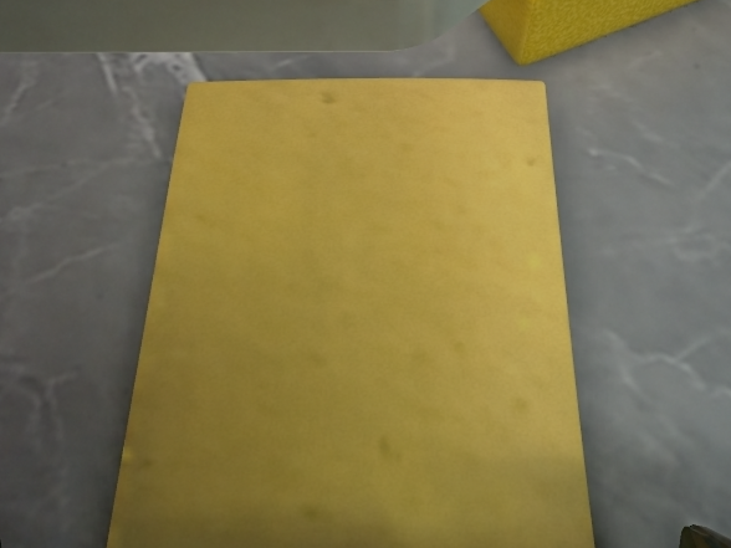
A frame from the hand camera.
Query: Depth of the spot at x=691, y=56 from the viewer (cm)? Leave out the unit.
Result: 16.1
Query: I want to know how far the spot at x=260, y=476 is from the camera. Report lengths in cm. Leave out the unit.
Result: 10.9
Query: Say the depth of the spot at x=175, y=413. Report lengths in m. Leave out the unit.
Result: 0.113
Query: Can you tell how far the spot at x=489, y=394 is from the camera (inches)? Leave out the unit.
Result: 4.4
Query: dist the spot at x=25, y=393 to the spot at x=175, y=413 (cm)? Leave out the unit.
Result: 4.1
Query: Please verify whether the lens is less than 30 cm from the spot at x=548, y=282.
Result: yes
